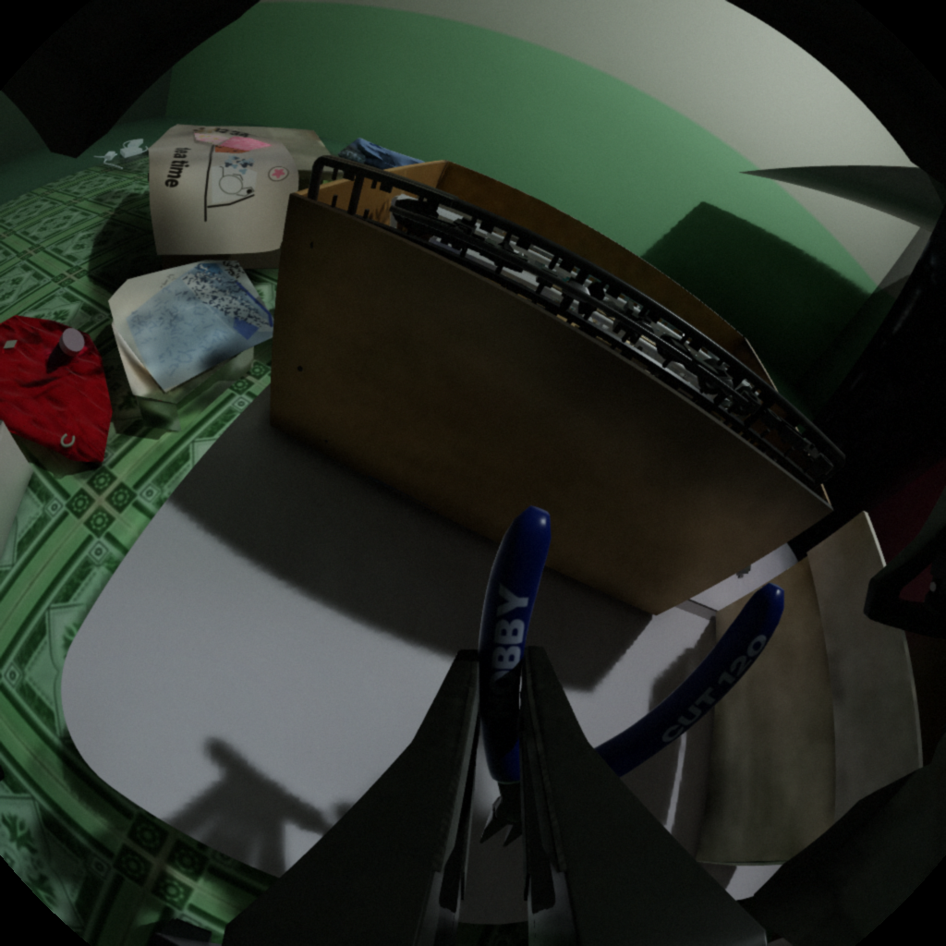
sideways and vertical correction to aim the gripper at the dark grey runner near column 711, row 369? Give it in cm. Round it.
Right 8 cm / up 5 cm.
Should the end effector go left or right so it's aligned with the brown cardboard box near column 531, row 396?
Right.
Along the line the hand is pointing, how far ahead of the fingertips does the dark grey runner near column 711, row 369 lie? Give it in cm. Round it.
About 8 cm.
